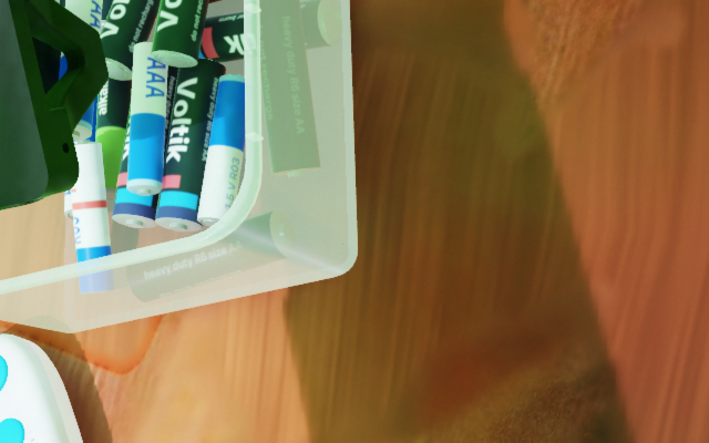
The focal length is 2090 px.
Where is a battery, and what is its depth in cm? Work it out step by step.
Location: (198, 102)
Opposite edges: (177, 231), (203, 57)
Apparent span = sqrt((203 - 177)**2 + (231 - 57)**2) = 176 px
Physical span ~ 5.2 cm
Depth = focal length * physical span / apparent span = 2090 * 5.2 / 176 = 61.8 cm
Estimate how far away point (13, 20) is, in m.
0.47
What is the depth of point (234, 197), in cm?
60.4
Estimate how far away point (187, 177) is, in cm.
60.5
